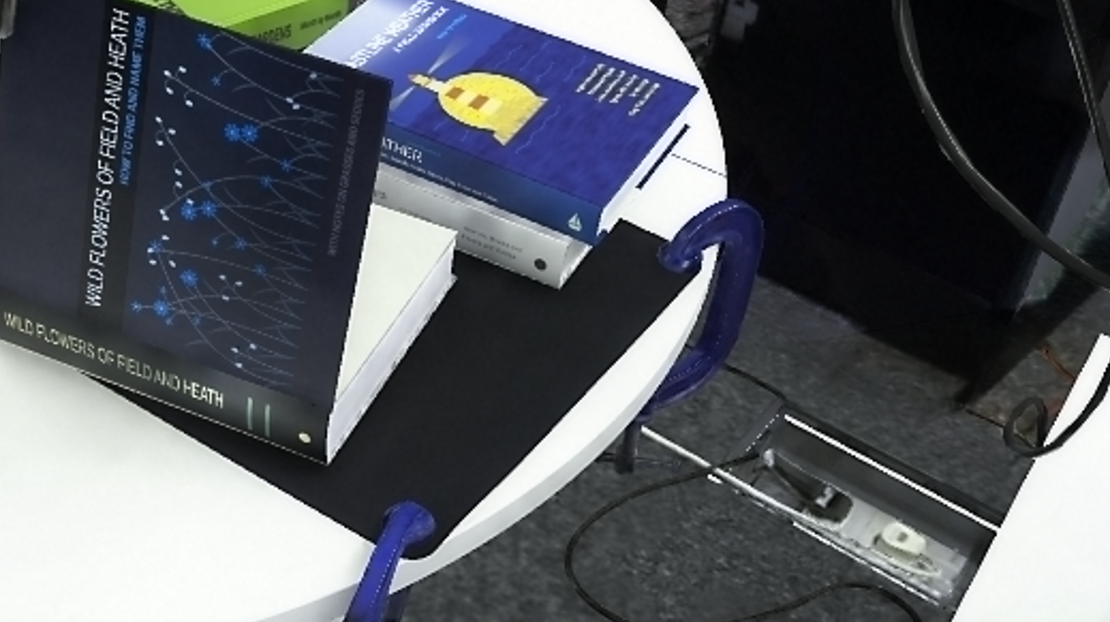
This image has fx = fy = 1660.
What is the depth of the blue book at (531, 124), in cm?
120.8
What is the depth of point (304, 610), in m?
0.905
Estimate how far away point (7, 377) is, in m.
1.022
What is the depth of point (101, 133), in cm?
93.9
